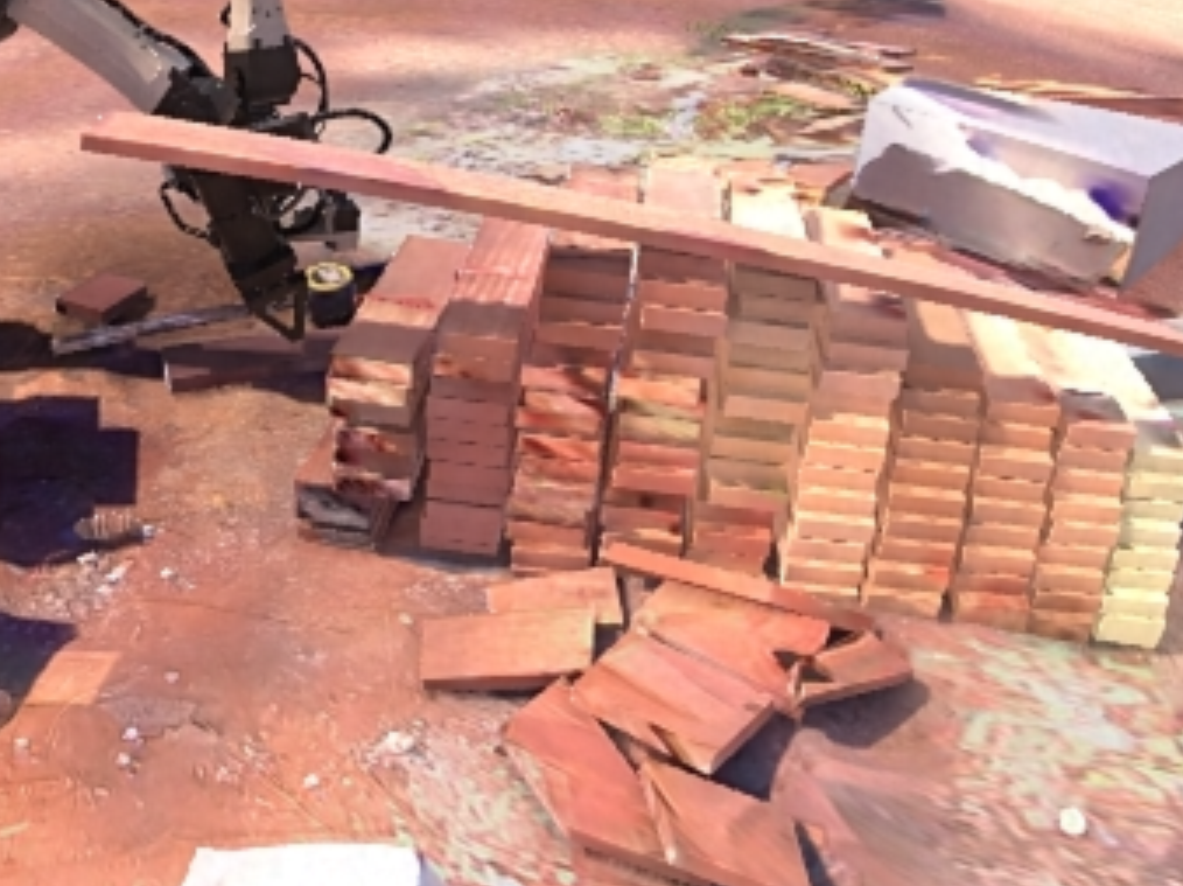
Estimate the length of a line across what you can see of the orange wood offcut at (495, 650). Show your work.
Real size ≈ 12.5 cm
Edge pixels: (423, 656), (594, 644)
Size in pixels = √((594 − 423)² + (656 − 644)²) = 171 px
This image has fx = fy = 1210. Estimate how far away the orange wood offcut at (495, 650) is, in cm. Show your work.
Distance = focal length × real size / size in pixels = 1210 × 12.5 / 171 = 88.5 cm
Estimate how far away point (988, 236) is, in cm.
171.1
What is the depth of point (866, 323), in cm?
92.9
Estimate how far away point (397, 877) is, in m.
0.580
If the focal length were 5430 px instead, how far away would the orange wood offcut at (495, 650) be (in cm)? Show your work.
Distance = focal length × real size / size in pixels = 5430 × 12.5 / 171 = 396.9 cm
